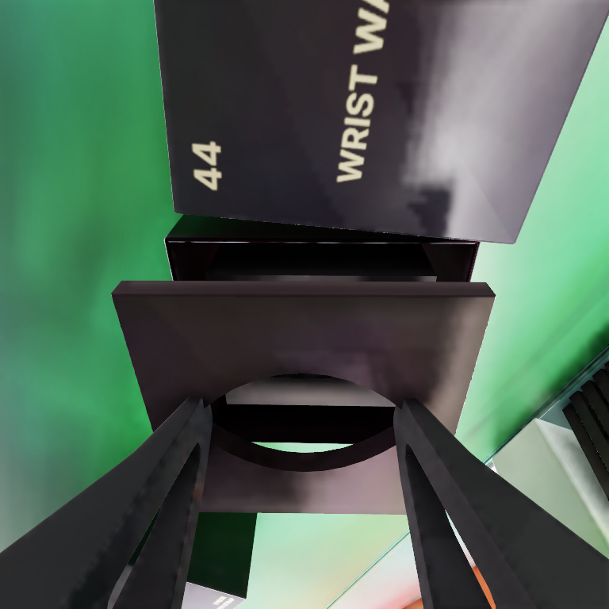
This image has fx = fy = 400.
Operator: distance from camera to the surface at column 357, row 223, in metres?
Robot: approximately 0.11 m
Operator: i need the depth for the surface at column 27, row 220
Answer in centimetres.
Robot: approximately 19 cm
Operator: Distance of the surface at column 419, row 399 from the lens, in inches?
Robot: approximately 4 in
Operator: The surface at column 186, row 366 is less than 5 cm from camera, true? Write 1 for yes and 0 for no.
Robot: 0
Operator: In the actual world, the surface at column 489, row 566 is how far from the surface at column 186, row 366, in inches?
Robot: approximately 3 in
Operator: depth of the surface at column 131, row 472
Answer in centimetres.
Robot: approximately 8 cm
